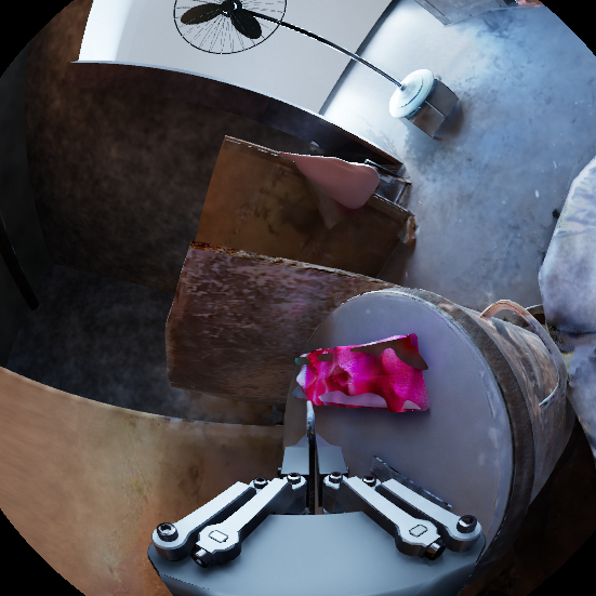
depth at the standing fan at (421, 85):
1.061m
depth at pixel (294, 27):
0.869m
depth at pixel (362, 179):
1.114m
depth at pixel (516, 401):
0.125m
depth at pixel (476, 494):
0.112m
